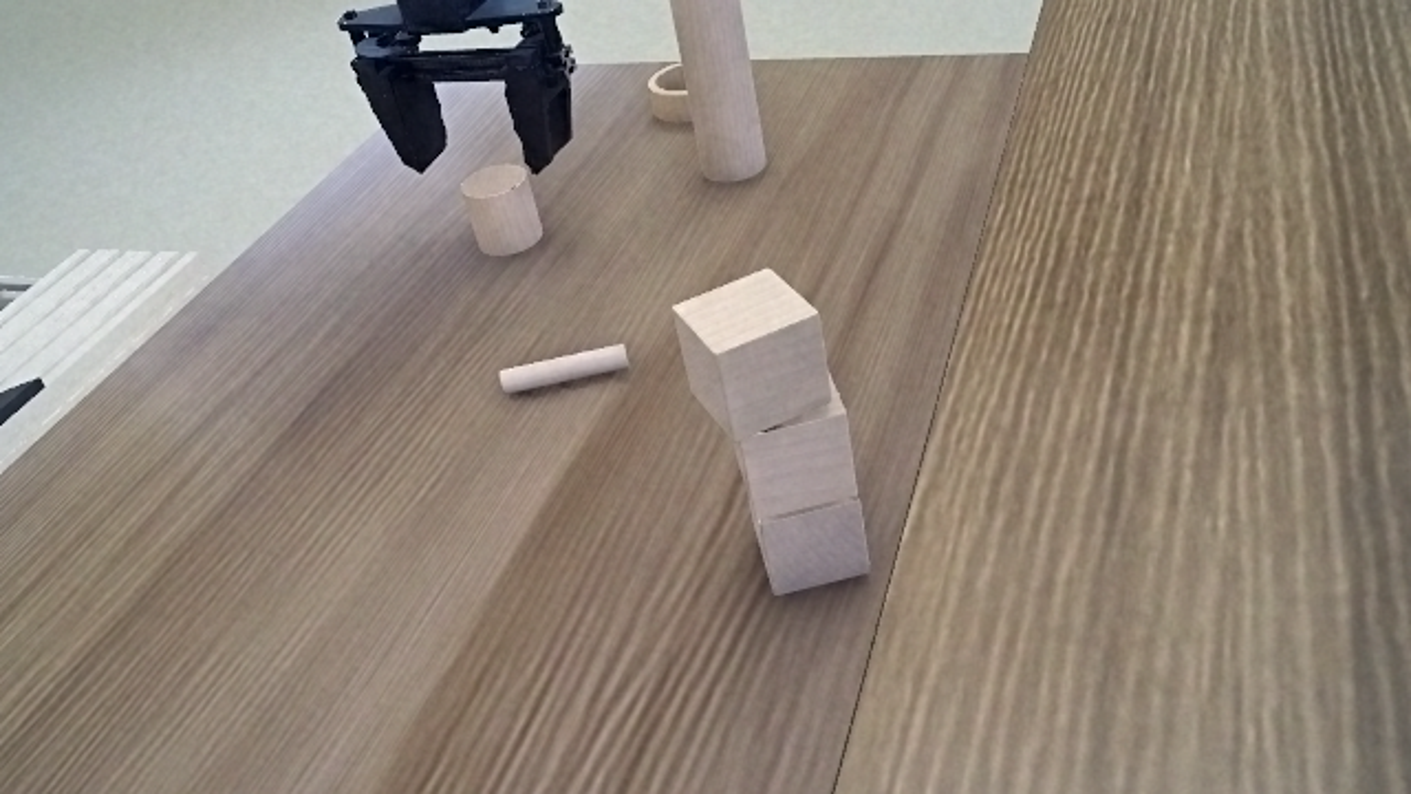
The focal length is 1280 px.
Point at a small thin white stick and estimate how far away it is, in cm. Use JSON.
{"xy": [550, 371], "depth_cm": 47.3}
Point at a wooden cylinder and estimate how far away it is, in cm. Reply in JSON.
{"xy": [508, 219], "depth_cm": 55.3}
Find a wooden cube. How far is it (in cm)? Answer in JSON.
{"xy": [794, 545], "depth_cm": 36.3}
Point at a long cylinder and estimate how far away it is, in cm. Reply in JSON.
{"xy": [726, 157], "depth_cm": 57.4}
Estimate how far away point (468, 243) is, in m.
0.579
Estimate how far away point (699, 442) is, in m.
0.437
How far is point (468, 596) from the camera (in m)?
0.396
